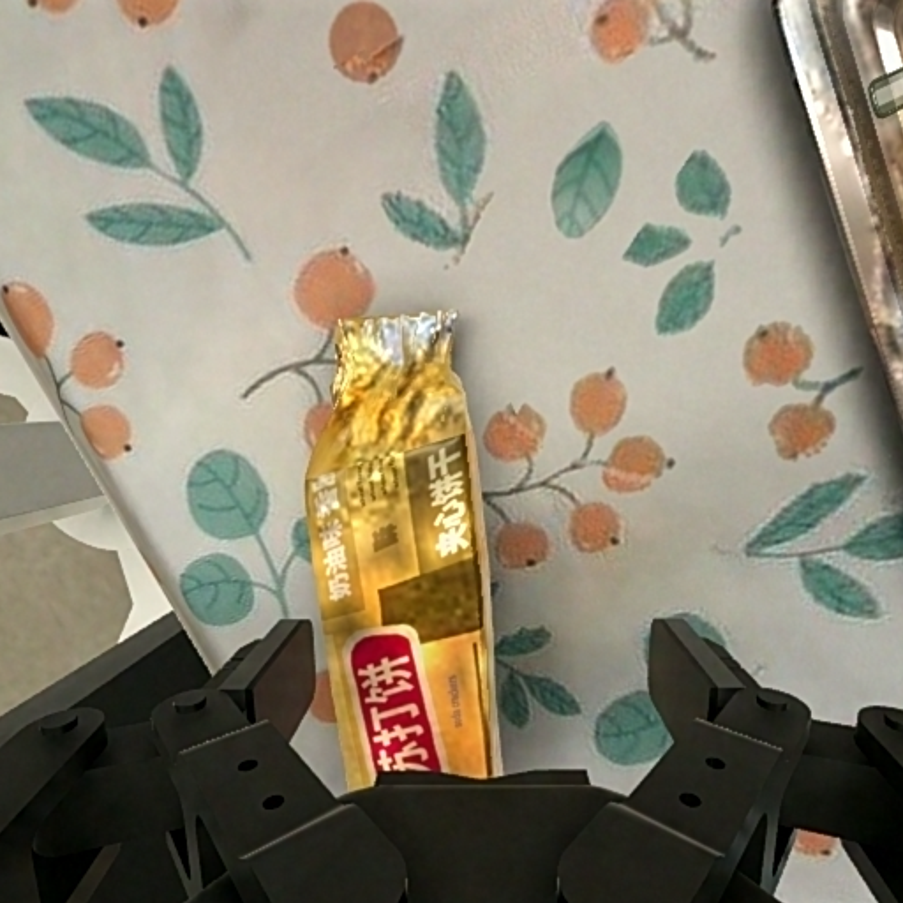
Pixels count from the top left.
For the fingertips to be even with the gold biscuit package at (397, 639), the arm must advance 1.4 in.
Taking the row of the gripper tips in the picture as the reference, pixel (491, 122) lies above it.
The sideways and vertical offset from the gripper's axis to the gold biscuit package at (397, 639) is 1.1 in to the left and 0.6 in down.
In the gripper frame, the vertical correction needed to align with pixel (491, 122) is 6.1 in up.
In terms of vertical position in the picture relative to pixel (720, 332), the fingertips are further down.
